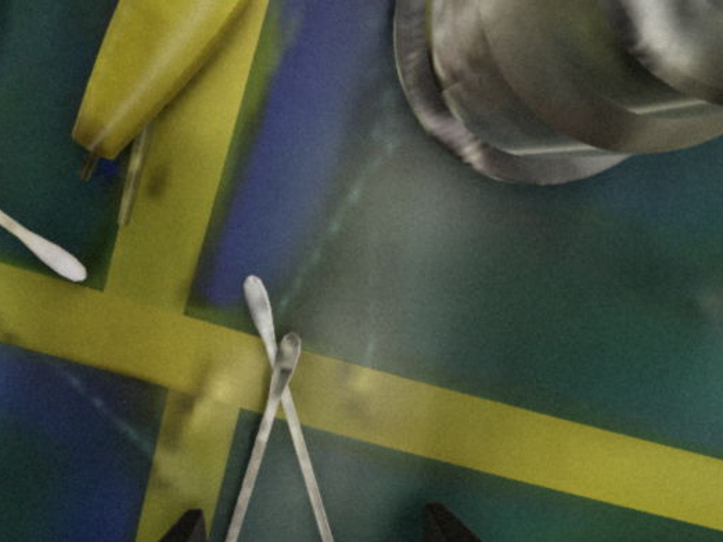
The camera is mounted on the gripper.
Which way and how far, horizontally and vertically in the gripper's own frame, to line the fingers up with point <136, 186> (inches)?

Left: 1.2 inches and up: 2.5 inches

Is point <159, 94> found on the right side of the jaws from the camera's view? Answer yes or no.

No

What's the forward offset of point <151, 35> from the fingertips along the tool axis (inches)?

~0.4 inches

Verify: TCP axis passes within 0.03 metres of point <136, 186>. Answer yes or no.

No

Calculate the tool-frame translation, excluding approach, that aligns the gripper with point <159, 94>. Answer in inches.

Left: 1.0 inches and up: 3.1 inches

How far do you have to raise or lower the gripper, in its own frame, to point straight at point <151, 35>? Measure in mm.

Up: 88 millimetres

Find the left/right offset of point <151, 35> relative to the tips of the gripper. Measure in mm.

Left: 25 millimetres

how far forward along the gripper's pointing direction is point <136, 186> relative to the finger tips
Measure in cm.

~1.3 centimetres

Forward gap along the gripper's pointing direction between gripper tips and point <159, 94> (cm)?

~1.0 centimetres

